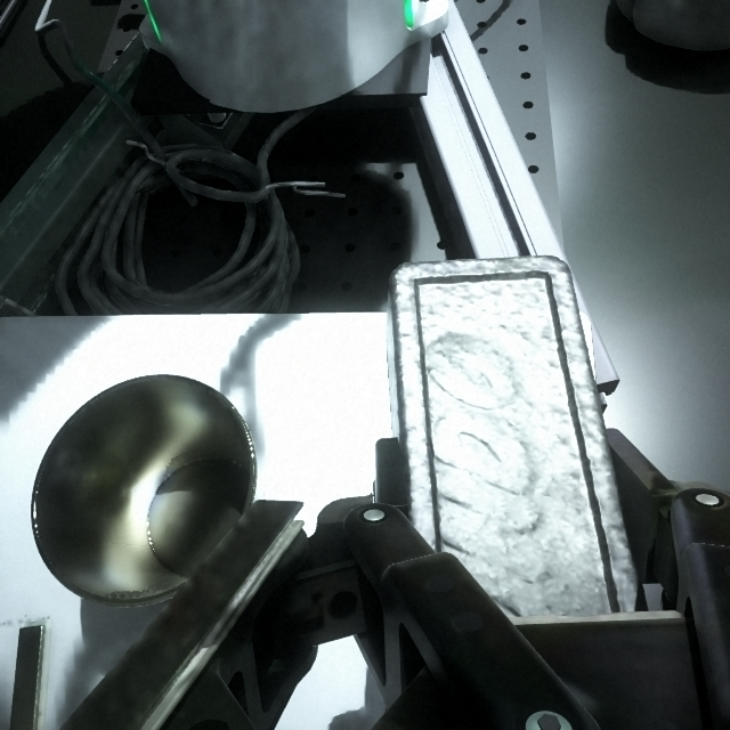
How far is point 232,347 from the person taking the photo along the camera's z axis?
28.6cm

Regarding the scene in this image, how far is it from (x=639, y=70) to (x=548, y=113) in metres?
0.074

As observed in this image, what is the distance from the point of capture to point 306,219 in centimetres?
37.1

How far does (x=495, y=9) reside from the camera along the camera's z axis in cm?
43.2

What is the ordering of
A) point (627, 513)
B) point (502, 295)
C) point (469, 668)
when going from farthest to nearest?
point (502, 295) > point (627, 513) > point (469, 668)

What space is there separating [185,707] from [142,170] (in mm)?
346

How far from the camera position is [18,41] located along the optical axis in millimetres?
500

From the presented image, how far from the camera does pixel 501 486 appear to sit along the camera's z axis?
152mm

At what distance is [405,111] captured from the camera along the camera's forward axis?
0.401 metres

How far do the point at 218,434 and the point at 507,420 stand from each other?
0.396 feet

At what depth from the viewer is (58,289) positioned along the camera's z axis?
13.56 inches

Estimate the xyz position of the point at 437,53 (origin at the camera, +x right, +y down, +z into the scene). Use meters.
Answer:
(0.042, -0.183, 0.380)

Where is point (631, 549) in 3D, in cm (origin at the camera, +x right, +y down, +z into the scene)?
(5.8, 4.0, 14.3)

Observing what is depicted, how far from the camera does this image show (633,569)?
0.461ft

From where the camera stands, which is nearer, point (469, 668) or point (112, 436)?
point (469, 668)

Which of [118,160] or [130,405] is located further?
[118,160]

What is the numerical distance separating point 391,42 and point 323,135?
0.069 m
